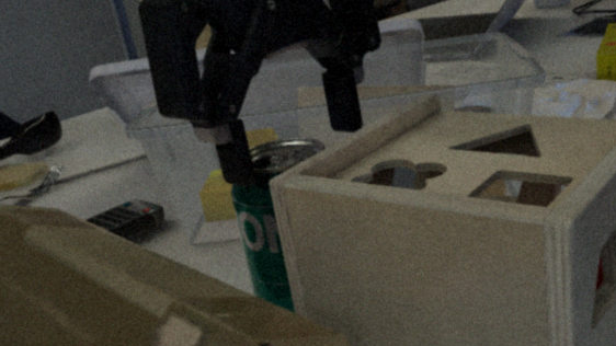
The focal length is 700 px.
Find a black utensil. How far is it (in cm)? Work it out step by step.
Pixel: (48, 134)
Edges: (22, 123), (36, 153)
Size in the image = √((36 - 22)² + (153 - 123)²) = 33 px
Physical size ≈ 4.2 cm
Distance = focal length × physical size / size in the image = 700 × 4.2 / 33 = 89.1 cm
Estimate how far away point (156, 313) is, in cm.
27.4
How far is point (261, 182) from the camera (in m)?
0.394
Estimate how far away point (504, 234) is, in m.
0.253
